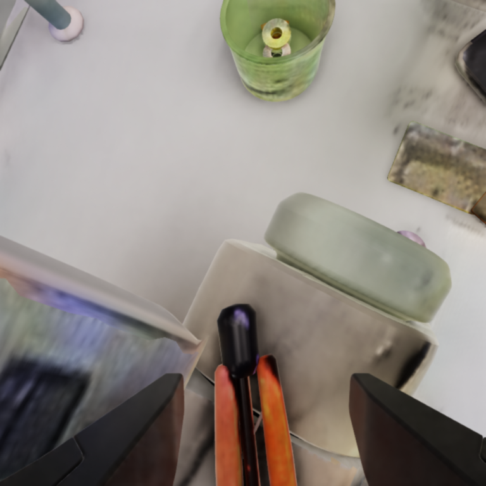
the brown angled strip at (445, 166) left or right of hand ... right
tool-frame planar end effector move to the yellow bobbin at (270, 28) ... right 1.6 centimetres, up 15.3 centimetres
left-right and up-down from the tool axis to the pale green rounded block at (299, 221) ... right 1.5 centimetres, up 3.1 centimetres
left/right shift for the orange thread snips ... left 0.8 centimetres
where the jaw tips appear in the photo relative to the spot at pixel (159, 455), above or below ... above
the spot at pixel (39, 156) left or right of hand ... left
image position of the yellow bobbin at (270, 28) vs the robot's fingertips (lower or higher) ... higher
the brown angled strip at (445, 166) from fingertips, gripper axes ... right 15.0 centimetres, up 4.6 centimetres, forward 24.5 centimetres
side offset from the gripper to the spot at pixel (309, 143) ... right 4.8 centimetres
